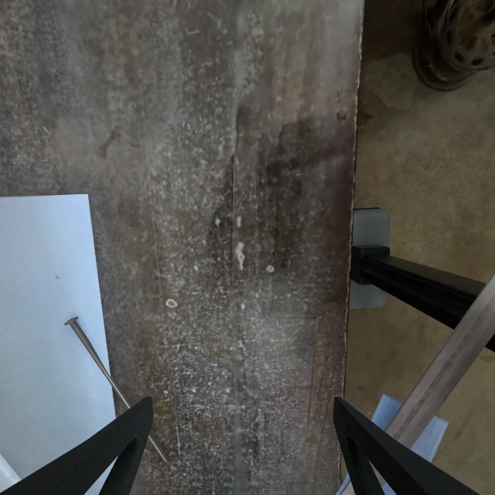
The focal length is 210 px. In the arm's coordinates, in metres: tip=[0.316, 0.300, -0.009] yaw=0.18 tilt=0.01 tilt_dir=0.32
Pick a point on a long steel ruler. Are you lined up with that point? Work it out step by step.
Long steel ruler: at (475, 338)
Spot straight below the gripper: (244, 327)
Error right in the image ≈ 0.193 m
Error up in the image ≈ -0.009 m
Image right, in the arm's axes = (cos(yaw), sin(yaw)) = (cos(0.18), sin(0.18)) = (0.984, 0.179)
Image up, in the arm's axes = (-sin(yaw), cos(yaw)) = (-0.179, 0.984)
Move = error right · image right + error up · image up = 0.193 · (0.984, 0.179) + (-0.009) · (-0.179, 0.984) = (0.192, 0.026) m
Target = tip + move = (0.316, 0.300) + (0.192, 0.026) = (0.508, 0.326) m
Length of the move = √(0.192² + 0.026²) = 0.194 m
Lined up (within 0.02 m)? 0.194 ≥ 0.02, so no
